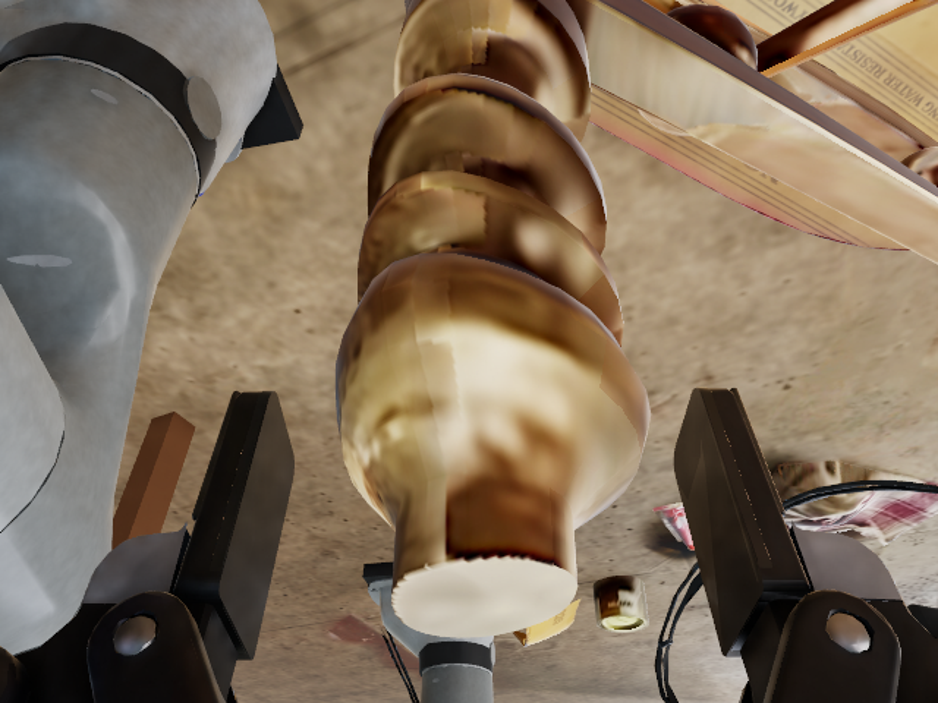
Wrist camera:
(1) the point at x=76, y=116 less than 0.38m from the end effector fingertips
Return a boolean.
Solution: true
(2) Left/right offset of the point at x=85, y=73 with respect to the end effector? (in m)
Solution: 0.189m left.
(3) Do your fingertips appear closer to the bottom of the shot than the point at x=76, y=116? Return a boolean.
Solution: True.
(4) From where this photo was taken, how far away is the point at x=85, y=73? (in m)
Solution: It's roughly 0.336m from the lens.
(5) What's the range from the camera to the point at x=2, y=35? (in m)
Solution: I'd say 0.377m.
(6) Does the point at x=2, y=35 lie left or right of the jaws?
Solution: Should be left.
